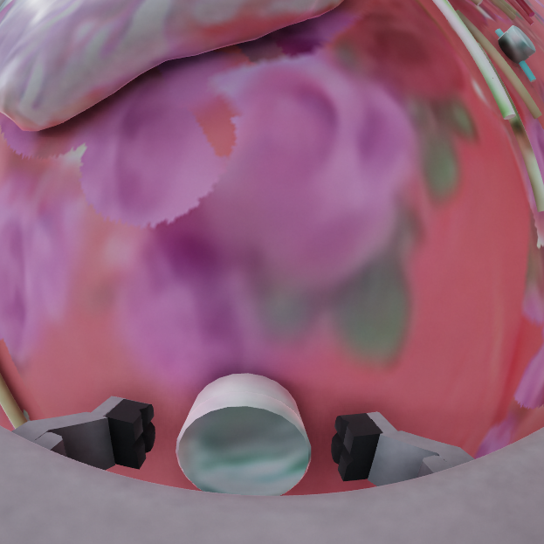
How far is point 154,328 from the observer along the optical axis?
91 mm

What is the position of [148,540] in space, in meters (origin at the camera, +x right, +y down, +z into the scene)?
(-0.014, 0.033, 0.019)

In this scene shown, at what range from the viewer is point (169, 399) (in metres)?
0.091

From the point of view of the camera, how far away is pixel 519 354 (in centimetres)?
10.3

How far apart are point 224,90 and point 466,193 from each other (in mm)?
116

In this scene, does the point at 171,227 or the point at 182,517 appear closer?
the point at 182,517

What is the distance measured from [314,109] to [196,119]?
0.047 m

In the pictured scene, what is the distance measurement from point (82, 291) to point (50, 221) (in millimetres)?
36

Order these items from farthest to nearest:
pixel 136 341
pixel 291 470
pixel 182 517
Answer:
1. pixel 136 341
2. pixel 291 470
3. pixel 182 517

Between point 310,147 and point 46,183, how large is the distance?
11.5 cm

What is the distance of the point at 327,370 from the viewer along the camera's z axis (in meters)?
0.095

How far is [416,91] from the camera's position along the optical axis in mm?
102

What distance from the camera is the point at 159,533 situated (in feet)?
0.069

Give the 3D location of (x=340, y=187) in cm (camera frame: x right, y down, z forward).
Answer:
(2.6, -3.2, 9.7)

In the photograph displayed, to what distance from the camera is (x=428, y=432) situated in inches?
3.85

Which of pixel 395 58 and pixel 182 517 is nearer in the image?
pixel 182 517

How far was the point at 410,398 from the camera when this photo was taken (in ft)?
0.320
